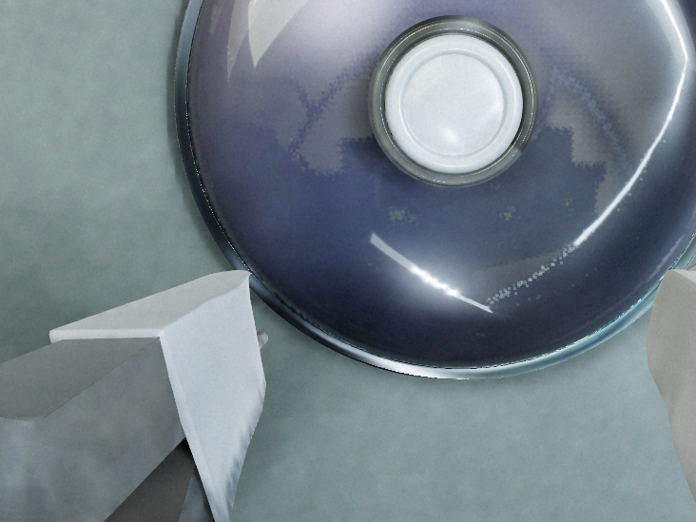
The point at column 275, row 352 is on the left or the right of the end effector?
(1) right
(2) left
(2)

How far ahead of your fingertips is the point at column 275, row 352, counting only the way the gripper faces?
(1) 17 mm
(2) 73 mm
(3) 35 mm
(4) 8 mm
(2)

